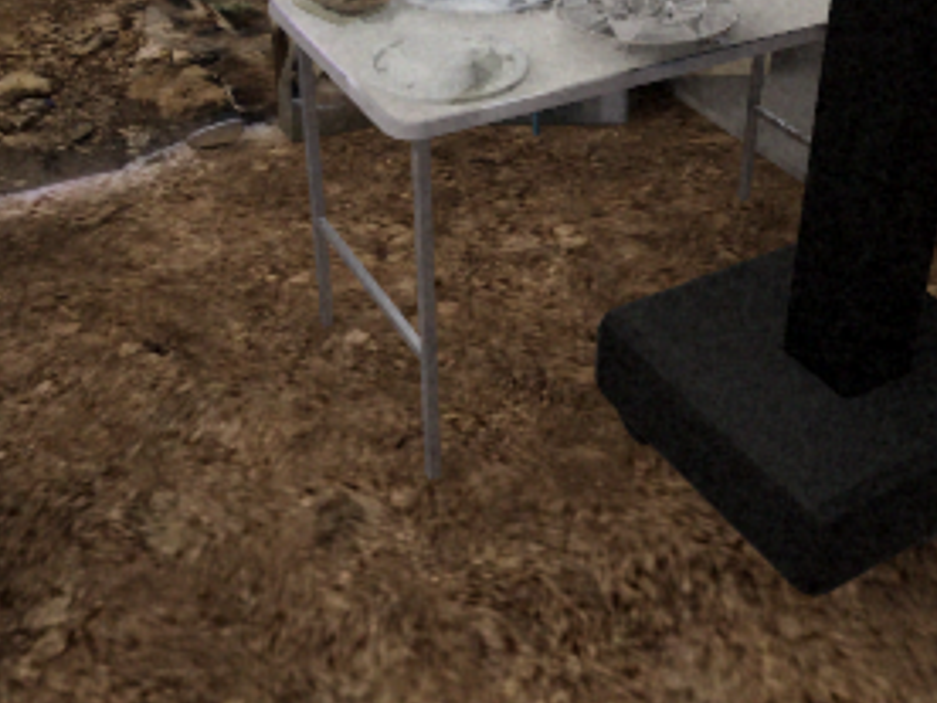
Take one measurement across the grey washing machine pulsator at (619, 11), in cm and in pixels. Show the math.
True size: about 30.7 cm
Edge pixels: (554, 11), (739, 11)
Size in pixels = 739 - 554 = 185 px
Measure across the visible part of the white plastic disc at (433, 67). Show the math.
True size: about 25.8 cm
Edge pixels: (359, 67), (528, 67)
Size in pixels = 528 - 359 = 169 px
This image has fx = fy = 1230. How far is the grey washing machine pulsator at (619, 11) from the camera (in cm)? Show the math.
Distance from the camera = focal length * true size / size in pixels = 1230 * 30.7 / 185 = 204.1 cm
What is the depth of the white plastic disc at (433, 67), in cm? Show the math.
Distance from the camera = focal length * true size / size in pixels = 1230 * 25.8 / 169 = 187.8 cm
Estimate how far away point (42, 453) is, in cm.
213.8
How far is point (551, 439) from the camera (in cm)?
221.7
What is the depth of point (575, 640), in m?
1.836
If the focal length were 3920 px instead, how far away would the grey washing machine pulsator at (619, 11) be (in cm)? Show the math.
Distance from the camera = focal length * true size / size in pixels = 3920 * 30.7 / 185 = 650.5 cm
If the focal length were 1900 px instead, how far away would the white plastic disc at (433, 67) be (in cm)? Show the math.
Distance from the camera = focal length * true size / size in pixels = 1900 * 25.8 / 169 = 290.1 cm
